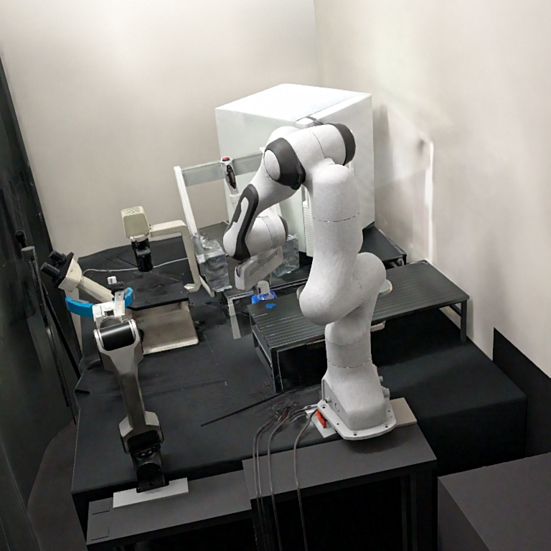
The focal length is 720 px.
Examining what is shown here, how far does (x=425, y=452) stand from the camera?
172.0 centimetres

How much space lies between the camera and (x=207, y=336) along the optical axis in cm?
227.5

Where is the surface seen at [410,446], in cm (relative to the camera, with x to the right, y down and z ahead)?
(32.7, 41.5, 174.3)

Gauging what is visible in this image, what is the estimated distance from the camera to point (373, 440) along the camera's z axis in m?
1.77

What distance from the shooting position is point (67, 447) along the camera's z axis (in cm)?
300.4

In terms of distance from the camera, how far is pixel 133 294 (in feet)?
6.85

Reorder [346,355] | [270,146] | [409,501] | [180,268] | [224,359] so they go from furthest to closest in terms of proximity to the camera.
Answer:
[180,268]
[224,359]
[409,501]
[346,355]
[270,146]

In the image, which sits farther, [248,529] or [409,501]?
[248,529]

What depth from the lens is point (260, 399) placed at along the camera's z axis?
196.1 centimetres

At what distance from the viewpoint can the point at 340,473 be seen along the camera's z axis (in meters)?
1.69

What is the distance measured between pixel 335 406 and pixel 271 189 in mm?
560

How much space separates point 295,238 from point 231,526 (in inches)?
41.96

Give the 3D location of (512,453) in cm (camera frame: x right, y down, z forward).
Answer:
(63.5, 47.5, 192.3)

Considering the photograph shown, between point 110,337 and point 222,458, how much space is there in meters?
0.44

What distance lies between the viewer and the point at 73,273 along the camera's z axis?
2.08m

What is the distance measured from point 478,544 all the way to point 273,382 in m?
0.68

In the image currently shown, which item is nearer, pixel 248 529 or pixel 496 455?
pixel 496 455
